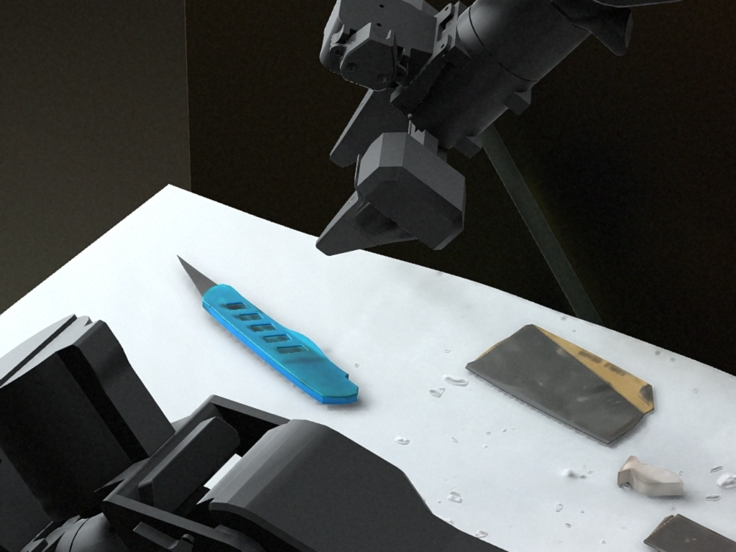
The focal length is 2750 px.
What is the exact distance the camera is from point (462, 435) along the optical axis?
1.812 metres

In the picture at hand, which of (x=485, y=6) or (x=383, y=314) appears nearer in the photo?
(x=485, y=6)

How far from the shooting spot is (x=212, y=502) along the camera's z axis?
1.010 metres

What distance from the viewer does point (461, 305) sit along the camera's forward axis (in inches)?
76.10

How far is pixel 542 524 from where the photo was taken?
5.704 ft

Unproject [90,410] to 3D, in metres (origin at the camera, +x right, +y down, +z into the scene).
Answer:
(-0.105, 0.051, 1.045)

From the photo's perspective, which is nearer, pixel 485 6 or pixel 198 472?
pixel 198 472

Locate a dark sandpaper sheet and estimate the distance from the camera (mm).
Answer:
(602, 399), 1840 mm

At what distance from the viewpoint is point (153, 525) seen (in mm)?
1019

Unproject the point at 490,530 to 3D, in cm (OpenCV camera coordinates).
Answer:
(7.7, 16.0, 173.3)

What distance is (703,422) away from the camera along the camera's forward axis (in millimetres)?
1827

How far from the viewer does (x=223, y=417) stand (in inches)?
42.36

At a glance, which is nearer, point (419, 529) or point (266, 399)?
point (419, 529)

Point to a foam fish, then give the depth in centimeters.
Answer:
(649, 478), 176.0 centimeters

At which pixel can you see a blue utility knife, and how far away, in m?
(282,343), 1.875 m

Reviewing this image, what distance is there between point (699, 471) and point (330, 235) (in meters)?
0.353

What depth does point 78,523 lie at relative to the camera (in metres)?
1.103

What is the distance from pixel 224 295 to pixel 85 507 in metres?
0.869

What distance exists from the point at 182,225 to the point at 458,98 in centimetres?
51.5

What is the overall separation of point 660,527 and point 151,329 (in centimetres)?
39.6
